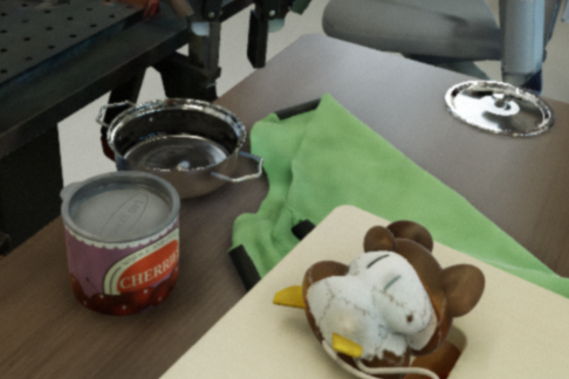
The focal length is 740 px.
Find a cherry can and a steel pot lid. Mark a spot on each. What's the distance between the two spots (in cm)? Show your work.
Cherry can: at (93, 263), depth ≈ 40.3 cm
Steel pot lid: at (525, 108), depth ≈ 67.1 cm
Difference in the image plane ≈ 33.0 cm
Depth difference = 67.1 - 40.3 = 26.8 cm
Straight-line distance = √(difference in the image plane² + depth difference²) = √(33.0² + 26.8²) = 42.5 cm
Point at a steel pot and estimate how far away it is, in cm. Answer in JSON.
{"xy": [198, 150], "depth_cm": 57.3}
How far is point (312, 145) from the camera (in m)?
0.575
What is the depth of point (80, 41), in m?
0.601
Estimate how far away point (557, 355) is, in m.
0.275
